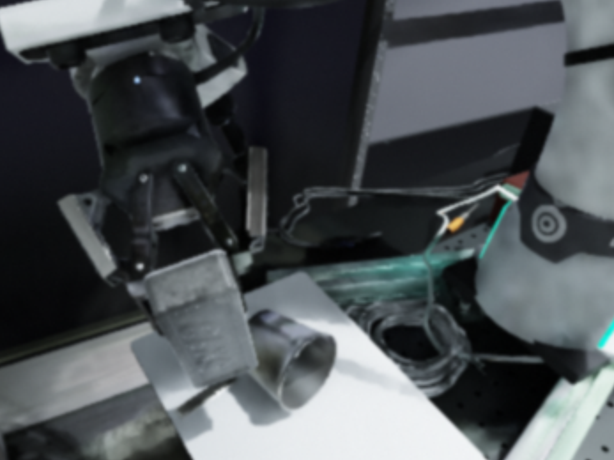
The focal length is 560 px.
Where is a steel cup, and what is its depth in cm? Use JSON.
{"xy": [289, 349], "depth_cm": 44.8}
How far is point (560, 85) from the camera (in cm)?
185.1
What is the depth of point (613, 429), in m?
0.527
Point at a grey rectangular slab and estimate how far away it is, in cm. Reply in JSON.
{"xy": [207, 340], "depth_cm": 36.4}
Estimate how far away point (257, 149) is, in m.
0.368
